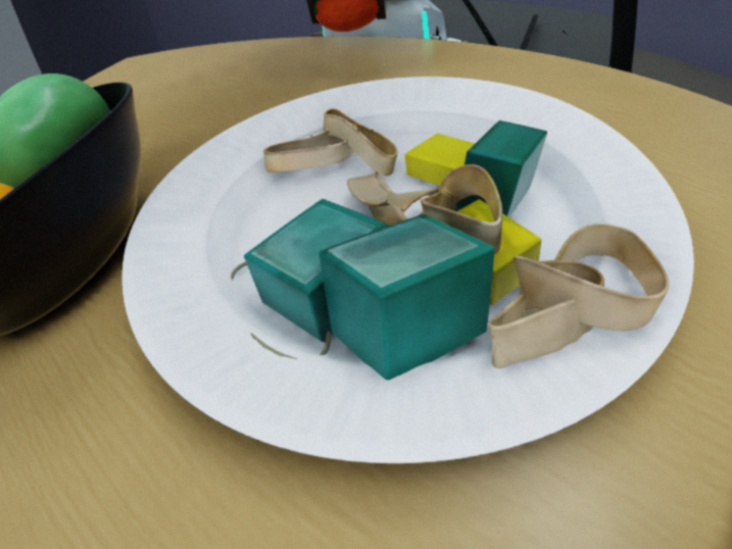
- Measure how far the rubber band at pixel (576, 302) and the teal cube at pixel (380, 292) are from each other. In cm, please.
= 5.1
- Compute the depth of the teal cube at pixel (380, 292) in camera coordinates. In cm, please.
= 9.8
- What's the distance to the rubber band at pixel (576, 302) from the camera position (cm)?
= 10.4
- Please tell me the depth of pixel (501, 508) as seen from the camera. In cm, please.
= 9.4
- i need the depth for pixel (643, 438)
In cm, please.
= 10.1
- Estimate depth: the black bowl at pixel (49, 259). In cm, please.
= 14.1
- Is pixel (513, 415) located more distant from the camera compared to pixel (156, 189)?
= No
